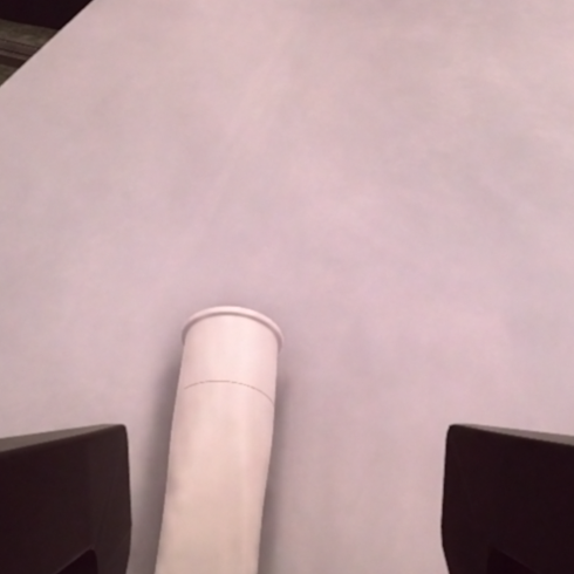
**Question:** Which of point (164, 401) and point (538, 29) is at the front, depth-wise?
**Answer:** That's point (164, 401).

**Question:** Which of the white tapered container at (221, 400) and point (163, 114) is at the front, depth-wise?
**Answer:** That's the white tapered container at (221, 400).

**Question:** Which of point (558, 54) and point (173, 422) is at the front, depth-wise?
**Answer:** That's point (173, 422).

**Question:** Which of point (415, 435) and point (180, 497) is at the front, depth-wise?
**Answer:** That's point (180, 497).

